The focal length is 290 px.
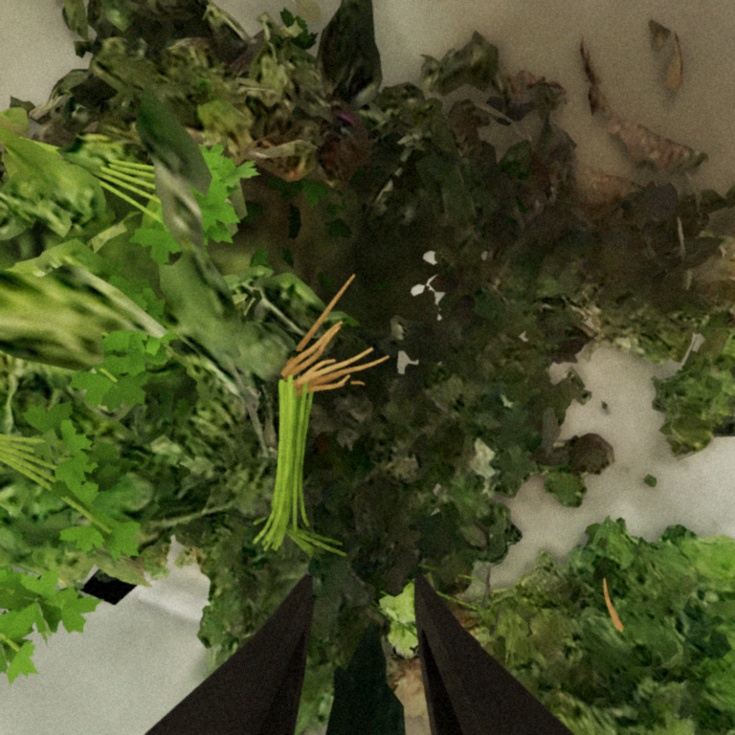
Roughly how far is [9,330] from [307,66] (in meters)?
0.17

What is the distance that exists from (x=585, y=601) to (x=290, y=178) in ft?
1.03

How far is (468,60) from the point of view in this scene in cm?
13.7

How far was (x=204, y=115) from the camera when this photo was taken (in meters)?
0.14

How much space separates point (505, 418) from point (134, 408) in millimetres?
219

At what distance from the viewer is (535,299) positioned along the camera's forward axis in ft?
0.65

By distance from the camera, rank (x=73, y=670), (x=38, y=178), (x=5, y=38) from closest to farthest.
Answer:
1. (x=38, y=178)
2. (x=5, y=38)
3. (x=73, y=670)

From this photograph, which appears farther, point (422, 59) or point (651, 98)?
point (422, 59)

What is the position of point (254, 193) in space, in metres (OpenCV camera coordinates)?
(-0.062, -0.096, 0.158)

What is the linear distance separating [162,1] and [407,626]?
1.192 ft

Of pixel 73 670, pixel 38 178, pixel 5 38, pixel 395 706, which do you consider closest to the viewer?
pixel 395 706

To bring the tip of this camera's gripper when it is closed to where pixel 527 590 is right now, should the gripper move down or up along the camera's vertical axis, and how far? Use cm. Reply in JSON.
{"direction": "down", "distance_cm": 7.6}

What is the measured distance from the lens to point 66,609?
0.12m

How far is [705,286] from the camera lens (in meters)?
0.19

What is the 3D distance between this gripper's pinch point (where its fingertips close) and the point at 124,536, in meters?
0.10

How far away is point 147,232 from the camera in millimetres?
113

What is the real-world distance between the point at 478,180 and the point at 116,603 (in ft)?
1.21

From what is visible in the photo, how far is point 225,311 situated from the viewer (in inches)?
3.76

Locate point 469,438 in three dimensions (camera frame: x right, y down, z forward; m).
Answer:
(0.072, 0.050, 0.202)

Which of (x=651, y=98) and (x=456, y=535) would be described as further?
(x=456, y=535)

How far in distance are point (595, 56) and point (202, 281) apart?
0.19 metres

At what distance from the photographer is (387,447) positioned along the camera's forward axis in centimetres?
17.1

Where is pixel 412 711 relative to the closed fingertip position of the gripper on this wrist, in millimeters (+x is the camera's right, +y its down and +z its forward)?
(32, 154, 92)

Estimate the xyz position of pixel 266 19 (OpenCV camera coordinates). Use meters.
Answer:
(-0.048, -0.164, 0.135)

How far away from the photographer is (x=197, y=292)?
0.293 feet

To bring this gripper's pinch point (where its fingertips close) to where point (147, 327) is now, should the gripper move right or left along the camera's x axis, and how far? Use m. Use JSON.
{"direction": "left", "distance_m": 0.059}
